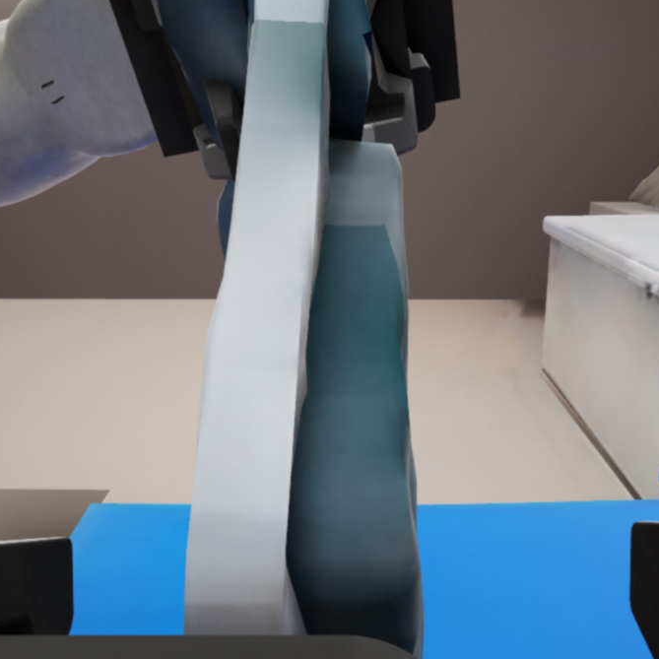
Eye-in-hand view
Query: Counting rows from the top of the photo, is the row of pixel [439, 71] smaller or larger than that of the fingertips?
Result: Smaller
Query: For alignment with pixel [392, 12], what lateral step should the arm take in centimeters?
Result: Right: 1.3 cm
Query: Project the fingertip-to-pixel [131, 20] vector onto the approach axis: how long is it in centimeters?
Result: 10.4 cm
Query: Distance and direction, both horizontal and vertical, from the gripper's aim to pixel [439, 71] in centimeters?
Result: Right: 3.2 cm / up: 11.0 cm
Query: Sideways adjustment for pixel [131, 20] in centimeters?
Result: Left: 6.4 cm
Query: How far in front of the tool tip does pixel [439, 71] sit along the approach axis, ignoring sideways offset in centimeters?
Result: 11.8 cm
